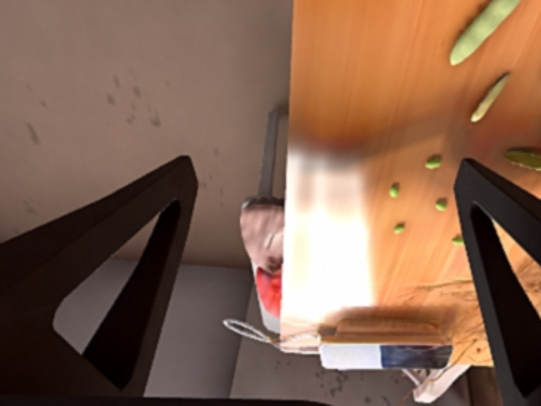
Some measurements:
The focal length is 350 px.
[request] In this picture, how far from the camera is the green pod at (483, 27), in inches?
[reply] 6.1in
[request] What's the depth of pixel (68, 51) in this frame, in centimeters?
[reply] 105.3cm
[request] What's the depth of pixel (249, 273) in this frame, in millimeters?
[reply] 1766mm
